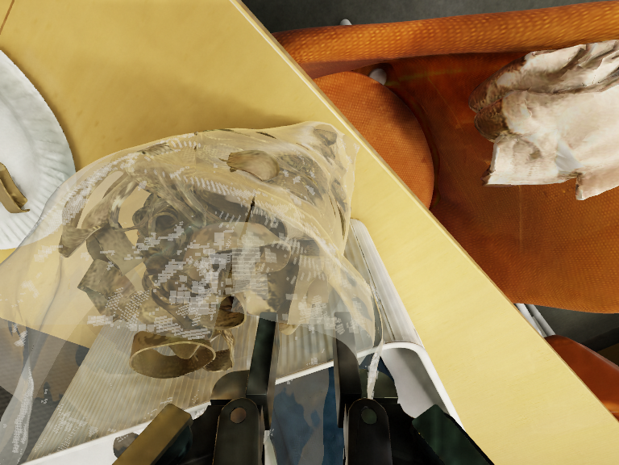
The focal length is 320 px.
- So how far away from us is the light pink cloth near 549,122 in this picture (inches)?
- I'd estimate 11.7 inches.
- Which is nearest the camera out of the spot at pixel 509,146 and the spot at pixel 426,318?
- The spot at pixel 509,146, I think.
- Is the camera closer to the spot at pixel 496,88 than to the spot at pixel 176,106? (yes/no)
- no
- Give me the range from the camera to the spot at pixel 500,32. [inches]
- About 11.6 inches.
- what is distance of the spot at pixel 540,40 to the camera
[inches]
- 11.1 inches.
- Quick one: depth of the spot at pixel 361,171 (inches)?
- The spot at pixel 361,171 sits about 12.1 inches away.
